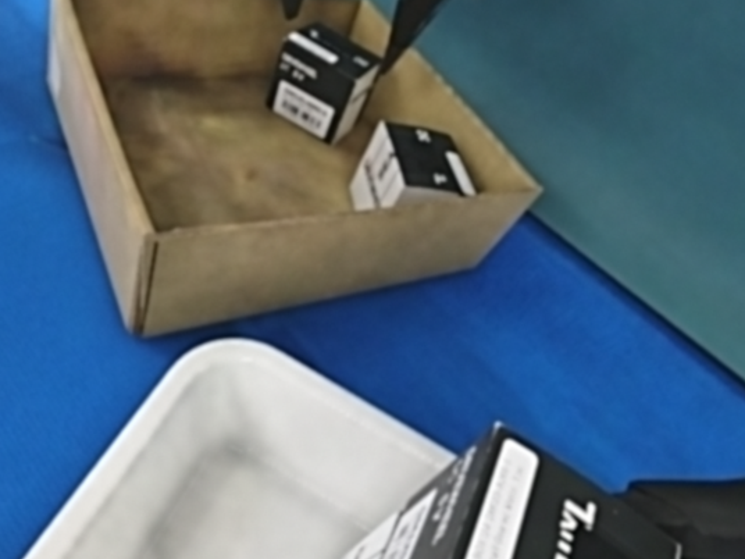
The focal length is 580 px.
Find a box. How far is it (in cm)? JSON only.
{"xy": [303, 88], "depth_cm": 39.4}
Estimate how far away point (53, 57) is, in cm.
34.4
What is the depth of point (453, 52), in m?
0.436
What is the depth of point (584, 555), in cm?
12.3
